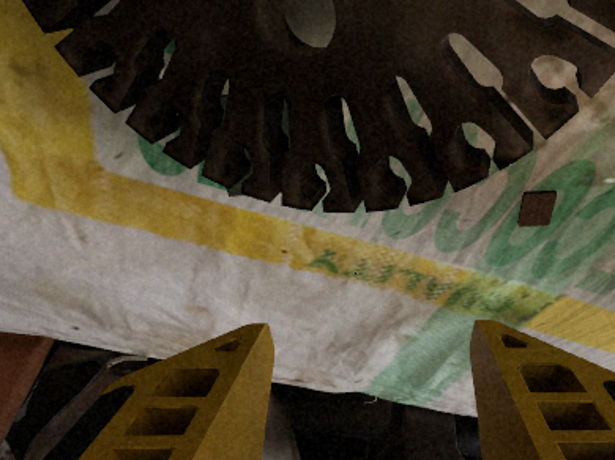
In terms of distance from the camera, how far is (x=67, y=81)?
0.725ft

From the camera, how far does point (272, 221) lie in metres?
0.27

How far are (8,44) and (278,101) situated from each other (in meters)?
0.13

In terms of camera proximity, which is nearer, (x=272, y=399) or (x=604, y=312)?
(x=604, y=312)

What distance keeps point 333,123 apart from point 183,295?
0.751ft

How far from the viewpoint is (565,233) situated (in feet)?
0.81

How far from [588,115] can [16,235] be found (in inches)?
12.05

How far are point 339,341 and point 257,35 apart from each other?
0.27 m

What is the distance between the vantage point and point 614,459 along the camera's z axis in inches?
3.09

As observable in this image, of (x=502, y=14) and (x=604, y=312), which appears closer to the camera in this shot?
(x=502, y=14)

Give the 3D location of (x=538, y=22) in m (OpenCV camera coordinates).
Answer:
(0.052, -0.047, 0.106)

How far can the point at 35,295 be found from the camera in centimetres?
36.0

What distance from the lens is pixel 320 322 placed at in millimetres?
346

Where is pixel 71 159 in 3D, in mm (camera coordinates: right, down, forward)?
(-108, -33, 256)

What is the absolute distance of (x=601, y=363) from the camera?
1.134 ft

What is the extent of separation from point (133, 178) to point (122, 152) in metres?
0.02

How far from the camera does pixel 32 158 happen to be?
0.26m

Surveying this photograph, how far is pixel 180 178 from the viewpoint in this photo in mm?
255

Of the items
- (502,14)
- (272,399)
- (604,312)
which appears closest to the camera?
(502,14)

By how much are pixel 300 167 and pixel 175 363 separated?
6.3cm

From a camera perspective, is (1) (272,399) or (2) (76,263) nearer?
(2) (76,263)

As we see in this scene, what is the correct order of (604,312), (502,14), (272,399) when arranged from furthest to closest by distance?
1. (272,399)
2. (604,312)
3. (502,14)

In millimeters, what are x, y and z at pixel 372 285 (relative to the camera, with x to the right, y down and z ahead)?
(43, 35, 304)
